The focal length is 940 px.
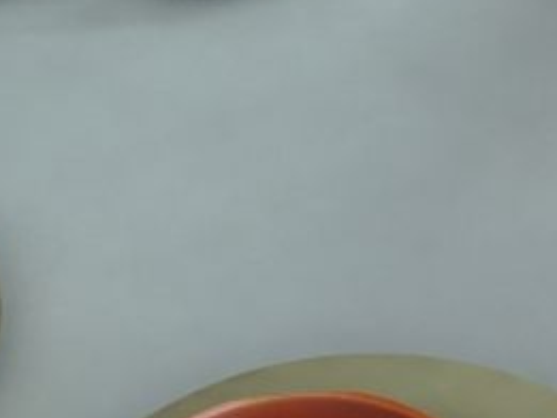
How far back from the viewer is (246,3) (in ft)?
1.34

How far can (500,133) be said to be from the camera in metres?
0.29

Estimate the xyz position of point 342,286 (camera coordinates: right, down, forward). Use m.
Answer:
(0.016, 0.020, 0.236)

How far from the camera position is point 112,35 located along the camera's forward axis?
0.39m

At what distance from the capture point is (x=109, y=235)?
0.871ft

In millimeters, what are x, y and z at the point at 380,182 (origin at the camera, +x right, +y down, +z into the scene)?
(30, -8, 276)

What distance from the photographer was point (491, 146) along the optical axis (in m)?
0.29

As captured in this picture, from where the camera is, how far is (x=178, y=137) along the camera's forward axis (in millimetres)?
311

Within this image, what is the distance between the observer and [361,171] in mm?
282

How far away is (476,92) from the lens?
0.32m

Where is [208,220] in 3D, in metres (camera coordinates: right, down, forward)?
(-0.020, 0.003, 0.267)

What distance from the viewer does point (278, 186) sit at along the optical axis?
0.28m
